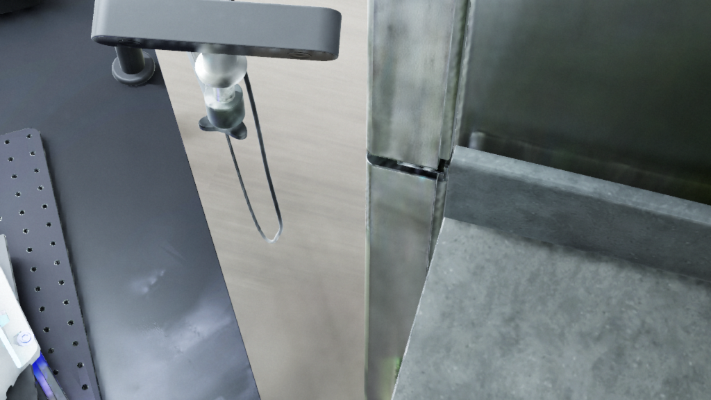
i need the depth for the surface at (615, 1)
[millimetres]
906 mm
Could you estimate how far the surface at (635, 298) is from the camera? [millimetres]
1111 mm
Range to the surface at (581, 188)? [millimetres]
1063 mm
